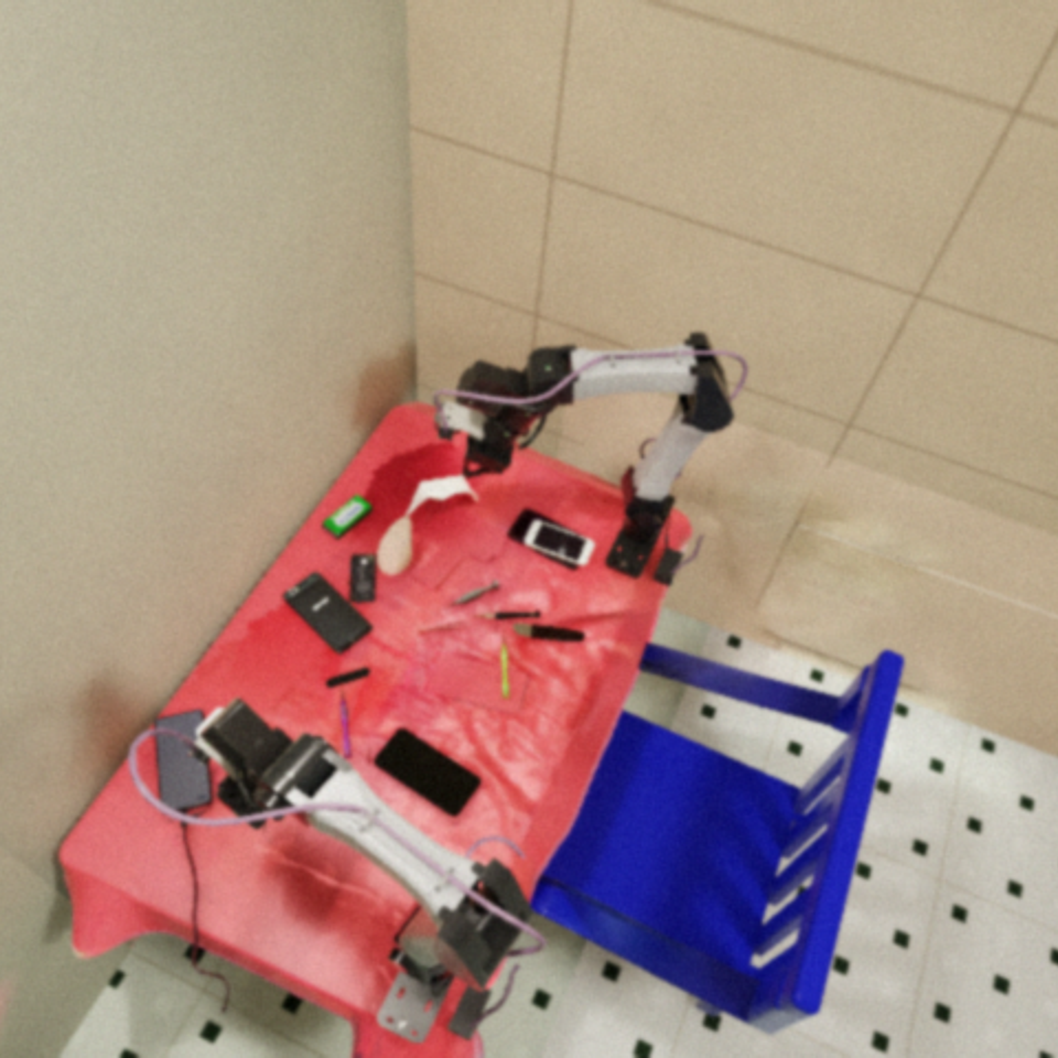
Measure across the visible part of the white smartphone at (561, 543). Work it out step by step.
Physical span ≈ 11.9 cm
Edge pixels: (529, 531), (590, 554)
Span in the image = √((590 − 529)² + (554 − 531)²) = 65 px
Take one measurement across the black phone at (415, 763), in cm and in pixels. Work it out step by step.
Physical span ≈ 15.9 cm
Edge pixels: (385, 743), (469, 799)
Span in the image = √((469 − 385)² + (799 − 743)²) = 101 px
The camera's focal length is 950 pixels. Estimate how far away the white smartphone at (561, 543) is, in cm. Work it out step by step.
Depth = focal length × physical span ÷ span in the image = 950 × 11.9 ÷ 65 = 173.9 cm
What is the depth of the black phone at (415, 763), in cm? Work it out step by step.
Depth = focal length × physical span ÷ span in the image = 950 × 15.9 ÷ 101 = 149.6 cm
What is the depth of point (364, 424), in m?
1.848
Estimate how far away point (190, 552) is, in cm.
141.8
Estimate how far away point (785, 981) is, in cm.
127.1
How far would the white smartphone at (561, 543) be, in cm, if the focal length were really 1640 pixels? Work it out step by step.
Depth = focal length × physical span ÷ span in the image = 1640 × 11.9 ÷ 65 = 300.2 cm
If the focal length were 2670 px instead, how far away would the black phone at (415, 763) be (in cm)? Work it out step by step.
Depth = focal length × physical span ÷ span in the image = 2670 × 15.9 ÷ 101 = 420.3 cm
